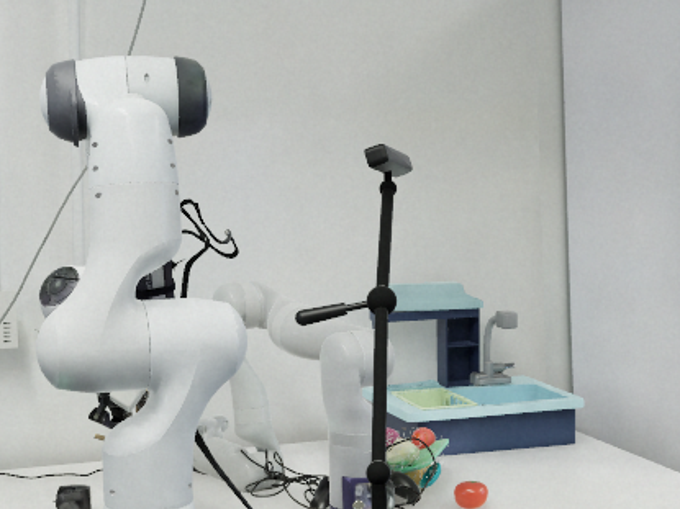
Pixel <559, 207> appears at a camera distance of 304 cm.
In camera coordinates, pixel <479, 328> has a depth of 296 cm.
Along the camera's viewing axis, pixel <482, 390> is 296 cm out.
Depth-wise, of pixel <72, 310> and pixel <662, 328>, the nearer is pixel <72, 310>.
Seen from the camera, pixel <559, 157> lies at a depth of 303 cm.
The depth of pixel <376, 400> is 175 cm.
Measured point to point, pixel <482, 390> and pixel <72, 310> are 156 cm apart.
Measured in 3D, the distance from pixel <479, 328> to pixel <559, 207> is 34 cm.
